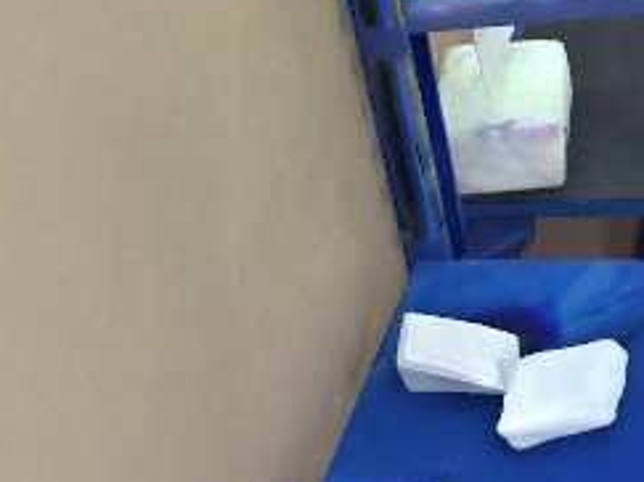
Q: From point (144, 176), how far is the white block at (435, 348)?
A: 25.1 cm.
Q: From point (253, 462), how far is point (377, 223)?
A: 23.2 cm.
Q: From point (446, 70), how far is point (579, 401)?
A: 34.4 cm.
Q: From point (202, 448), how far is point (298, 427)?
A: 11.3 cm.
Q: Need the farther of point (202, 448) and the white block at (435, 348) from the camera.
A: The white block at (435, 348).
